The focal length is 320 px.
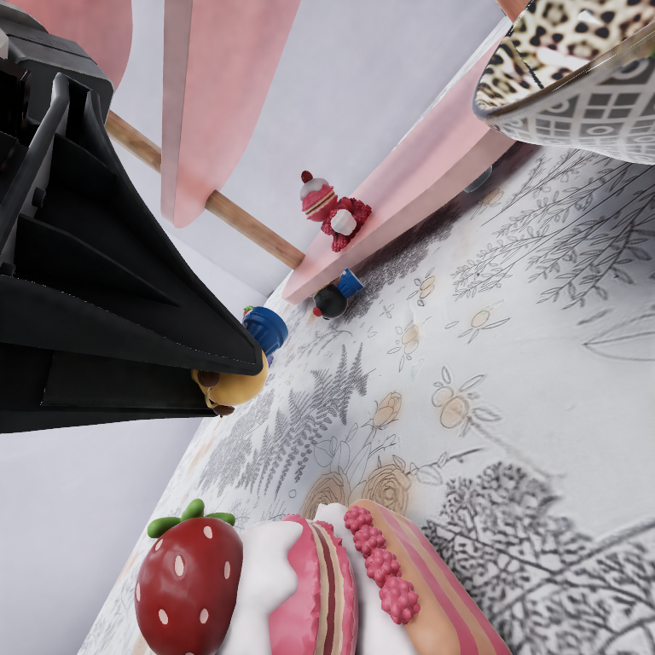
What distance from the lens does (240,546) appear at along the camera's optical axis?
0.226 ft

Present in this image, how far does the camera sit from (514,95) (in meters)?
0.106

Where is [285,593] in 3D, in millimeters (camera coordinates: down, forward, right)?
(51, 61, -8)

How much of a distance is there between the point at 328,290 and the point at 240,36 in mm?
191

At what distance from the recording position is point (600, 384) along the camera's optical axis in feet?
0.273

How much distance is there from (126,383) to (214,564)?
0.285ft

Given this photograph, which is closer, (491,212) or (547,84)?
(547,84)

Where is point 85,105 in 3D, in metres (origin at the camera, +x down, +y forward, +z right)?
(-0.083, 0.119, -0.090)

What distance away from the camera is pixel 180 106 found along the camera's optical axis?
0.707ft

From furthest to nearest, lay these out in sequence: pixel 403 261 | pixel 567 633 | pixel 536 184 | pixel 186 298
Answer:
pixel 403 261 → pixel 536 184 → pixel 186 298 → pixel 567 633

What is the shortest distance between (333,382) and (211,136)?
0.256m

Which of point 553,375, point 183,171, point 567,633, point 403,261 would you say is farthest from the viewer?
point 183,171

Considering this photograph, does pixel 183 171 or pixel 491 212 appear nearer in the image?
pixel 491 212

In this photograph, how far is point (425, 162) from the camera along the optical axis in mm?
226

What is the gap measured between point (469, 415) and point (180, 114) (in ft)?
0.848

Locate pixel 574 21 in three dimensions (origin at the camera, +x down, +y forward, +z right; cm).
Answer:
(-10.4, 10.9, 8.4)

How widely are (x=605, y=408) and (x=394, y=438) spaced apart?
75mm

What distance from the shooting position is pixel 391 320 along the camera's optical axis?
0.201m

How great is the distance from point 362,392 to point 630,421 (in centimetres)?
11.9

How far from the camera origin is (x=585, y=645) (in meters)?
0.060

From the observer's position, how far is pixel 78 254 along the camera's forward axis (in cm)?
8.8

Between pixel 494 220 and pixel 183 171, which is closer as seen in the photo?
pixel 494 220

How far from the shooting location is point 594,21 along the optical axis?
0.352 ft
